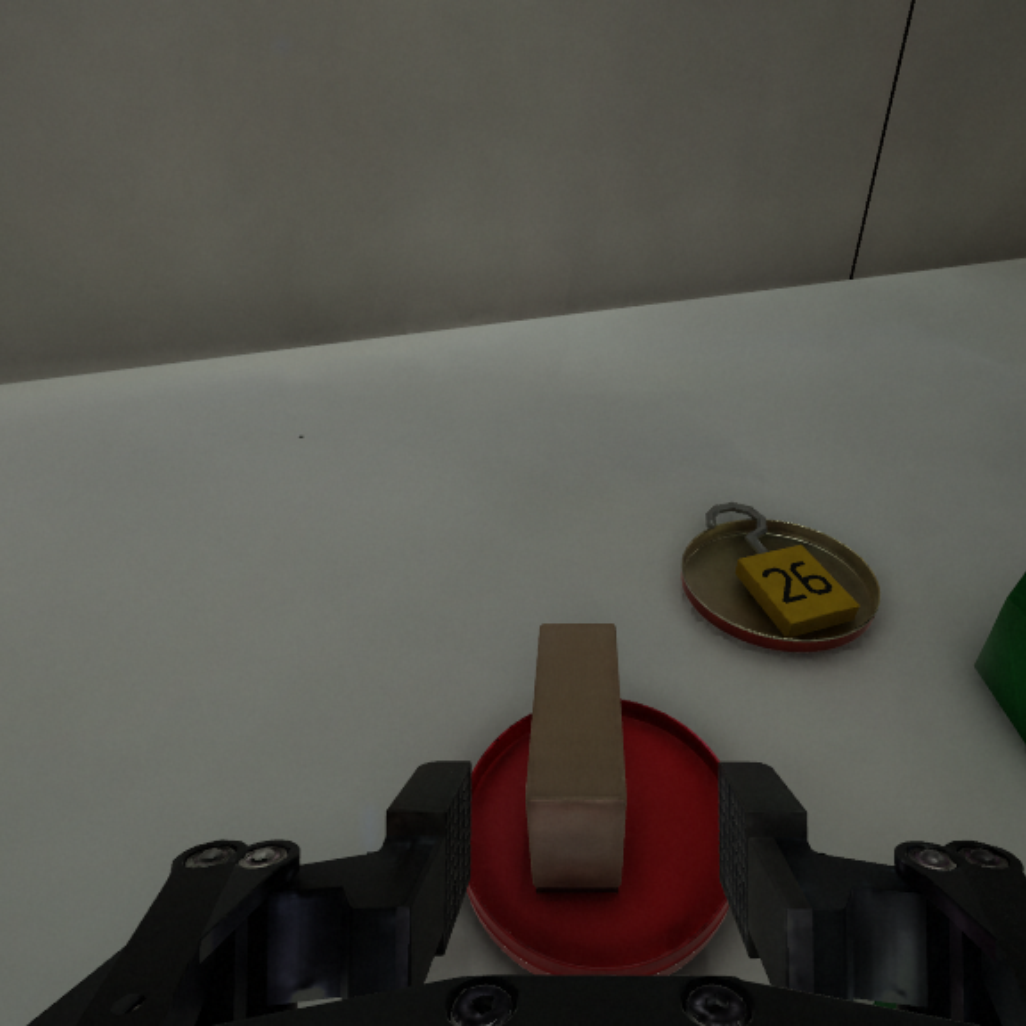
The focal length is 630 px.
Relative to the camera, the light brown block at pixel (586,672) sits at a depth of thirteen centimetres.
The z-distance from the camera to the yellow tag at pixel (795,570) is twenty-one centimetres.
